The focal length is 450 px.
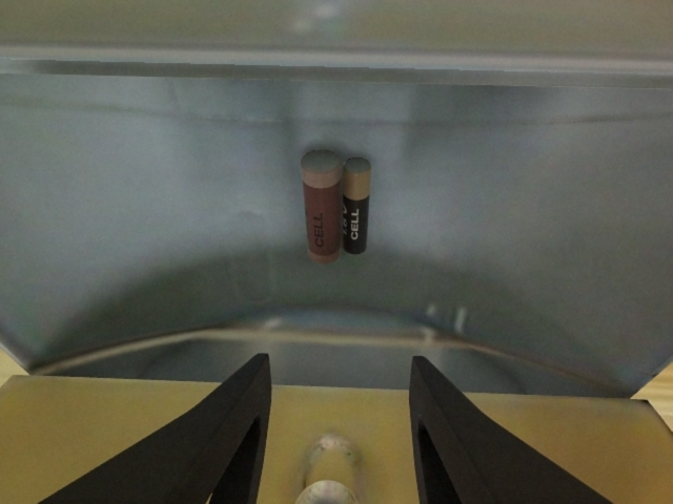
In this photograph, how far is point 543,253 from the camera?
0.16 meters

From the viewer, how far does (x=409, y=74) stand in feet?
0.24

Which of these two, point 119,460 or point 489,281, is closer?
point 119,460

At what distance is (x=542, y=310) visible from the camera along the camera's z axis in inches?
6.87

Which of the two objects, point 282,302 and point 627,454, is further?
point 282,302

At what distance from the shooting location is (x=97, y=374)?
0.19 meters

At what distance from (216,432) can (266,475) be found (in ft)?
0.24

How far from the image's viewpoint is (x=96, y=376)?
7.42 inches

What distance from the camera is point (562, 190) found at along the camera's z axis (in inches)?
5.57

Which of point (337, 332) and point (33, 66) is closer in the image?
point (33, 66)

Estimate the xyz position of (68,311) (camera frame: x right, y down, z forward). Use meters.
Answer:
(-0.096, 0.021, 0.162)

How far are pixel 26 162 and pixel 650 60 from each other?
14.7cm

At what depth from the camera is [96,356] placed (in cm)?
18.4

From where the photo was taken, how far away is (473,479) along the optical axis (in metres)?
0.06

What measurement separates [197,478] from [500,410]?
11.2 centimetres

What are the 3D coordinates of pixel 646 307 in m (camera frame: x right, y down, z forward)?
(0.093, 0.017, 0.137)

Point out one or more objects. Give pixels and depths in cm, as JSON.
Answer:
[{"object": "dark red battery", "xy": [328, 217], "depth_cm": 17.2}]

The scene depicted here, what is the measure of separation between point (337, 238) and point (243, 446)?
0.10 m
